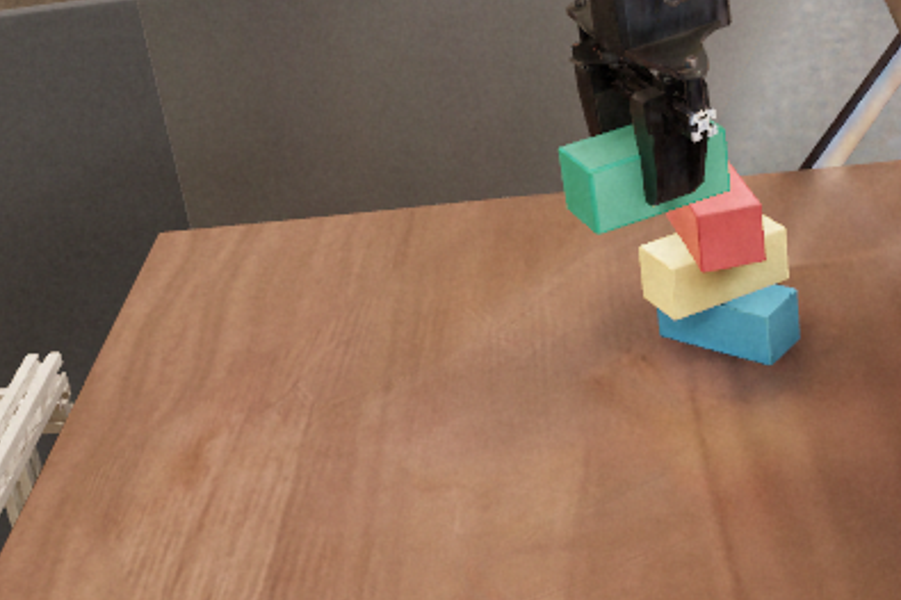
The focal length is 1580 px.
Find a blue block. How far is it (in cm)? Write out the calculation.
Pixel: (742, 327)
Edge pixels: (687, 342), (798, 319)
Apparent span = sqrt((798 - 687)^2 + (342 - 319)^2) = 113 px
Actual span ≈ 5.2 cm
Depth = focal length * actual span / apparent span = 1580 * 5.2 / 113 = 72.7 cm
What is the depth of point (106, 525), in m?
0.708
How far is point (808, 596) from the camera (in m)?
0.584
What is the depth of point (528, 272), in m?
0.845
